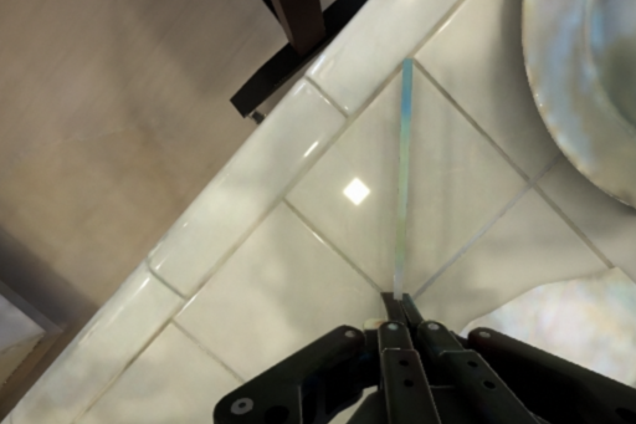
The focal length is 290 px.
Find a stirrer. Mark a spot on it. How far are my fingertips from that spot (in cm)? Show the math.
Where the fingertips would meet: at (393, 310), depth: about 16.6 cm
Stirrer: at (405, 177), depth: about 14.5 cm
Forward = object depth - fingertip depth = 14.5 - 16.6 = -2.1 cm
Right of the fingertips: about 0.3 cm
Down from the fingertips: about -7.1 cm
Total distance = sqrt(forward^2 + right^2 + down^2) = sqrt((-2.1)^2 + 0.3^2 + (-7.1)^2) = 7.4 cm
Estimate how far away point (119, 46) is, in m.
1.04
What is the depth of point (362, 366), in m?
0.11
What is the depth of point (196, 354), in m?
0.20
